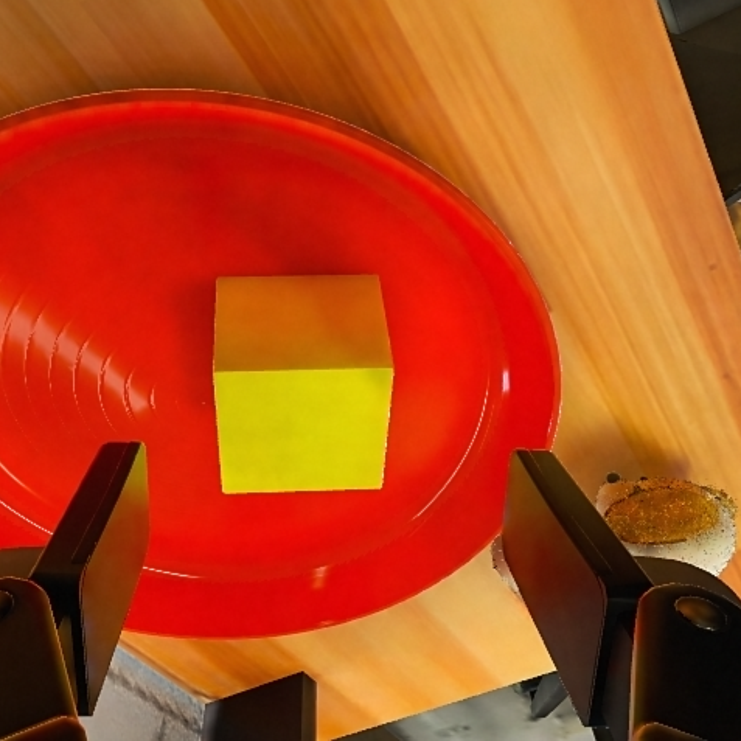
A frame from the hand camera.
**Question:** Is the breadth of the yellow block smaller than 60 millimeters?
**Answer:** Yep

